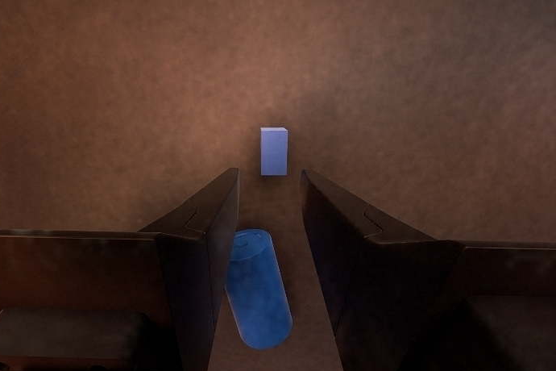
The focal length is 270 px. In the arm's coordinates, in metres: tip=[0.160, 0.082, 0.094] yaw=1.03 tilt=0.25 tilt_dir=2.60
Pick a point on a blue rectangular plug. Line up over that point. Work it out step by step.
Blue rectangular plug: pixel (271, 161)
Spot straight below the gripper: (267, 169)
Gap right in the image ≈ 0.002 m
Gap up in the image ≈ 0.003 m
Image right, in the arm's axes = (cos(yaw), sin(yaw)) = (cos(1.03), sin(1.03)) = (0.515, 0.857)
Image up, in the arm's axes = (-sin(yaw), cos(yaw)) = (-0.857, 0.515)
Move = gap right × image right + gap up × image up = 0.002 × (0.515, 0.857) + 0.003 × (-0.857, 0.515) = (-0.002, 0.003) m
Goal = tip + move = (0.160, 0.082) + (-0.002, 0.003) = (0.158, 0.085) m
Distance to move = √((-0.002)² + 0.003²) = 0.004 m
Lined up before moving (within 0.02 m)? 0.004 < 0.02, so yes
